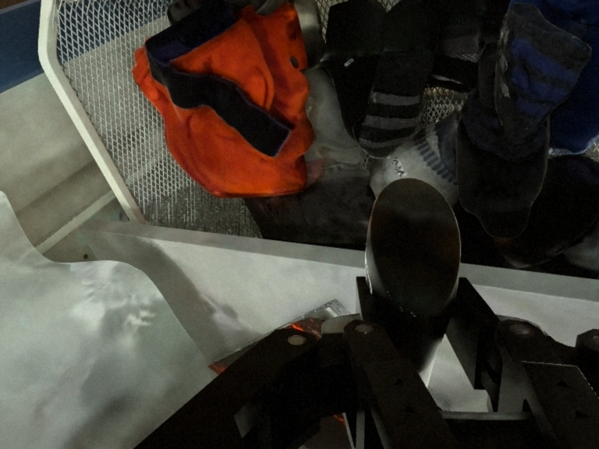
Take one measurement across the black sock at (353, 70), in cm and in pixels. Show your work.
Real size ~ 4.1 cm
Edge pixels: (322, 65), (375, 74)
Apparent size = sqrt((375 - 322)**2 + (74 - 65)**2) = 54 px
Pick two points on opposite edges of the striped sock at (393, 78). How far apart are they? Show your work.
Real size ~ 3.9 cm
Edge pixels: (375, 73), (425, 87)
Apparent size = sqrt((425 - 375)**2 + (87 - 73)**2) = 52 px
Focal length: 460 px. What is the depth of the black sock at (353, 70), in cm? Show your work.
Distance = focal length * real size / apparent size = 460 * 4.1 / 54 = 34.9 cm
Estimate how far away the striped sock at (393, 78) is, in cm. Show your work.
Distance = focal length * real size / apparent size = 460 * 3.9 / 52 = 34.5 cm
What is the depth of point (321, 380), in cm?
11.7
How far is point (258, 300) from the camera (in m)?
0.357
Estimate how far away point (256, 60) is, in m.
0.352
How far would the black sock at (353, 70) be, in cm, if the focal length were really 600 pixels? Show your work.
Distance = focal length * real size / apparent size = 600 * 4.1 / 54 = 45.6 cm
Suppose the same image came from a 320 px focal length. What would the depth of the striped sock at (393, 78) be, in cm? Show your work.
Distance = focal length * real size / apparent size = 320 * 3.9 / 52 = 24.0 cm
